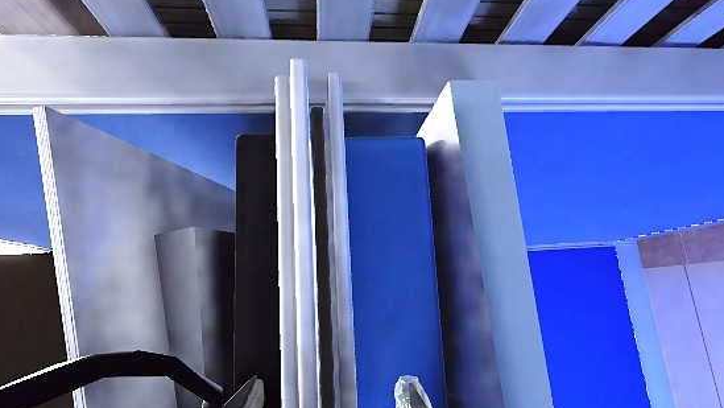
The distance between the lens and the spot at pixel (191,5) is 17.0cm.
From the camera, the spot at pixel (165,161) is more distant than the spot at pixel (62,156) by 5.0cm.
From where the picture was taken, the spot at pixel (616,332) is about 76.0cm away.
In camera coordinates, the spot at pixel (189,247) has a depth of 11.0cm.
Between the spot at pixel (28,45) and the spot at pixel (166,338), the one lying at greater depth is the spot at pixel (28,45).
